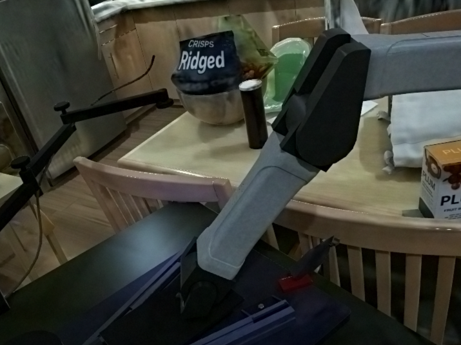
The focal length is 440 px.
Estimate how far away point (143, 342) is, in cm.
61.6
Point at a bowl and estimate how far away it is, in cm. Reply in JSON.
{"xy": [221, 107], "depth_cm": 123.4}
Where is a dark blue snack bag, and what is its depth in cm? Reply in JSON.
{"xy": [202, 74], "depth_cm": 118.0}
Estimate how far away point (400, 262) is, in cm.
117.0
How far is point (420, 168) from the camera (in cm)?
93.7
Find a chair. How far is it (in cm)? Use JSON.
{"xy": [129, 183], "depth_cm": 99.1}
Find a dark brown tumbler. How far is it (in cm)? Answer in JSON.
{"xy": [252, 125], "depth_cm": 113.5}
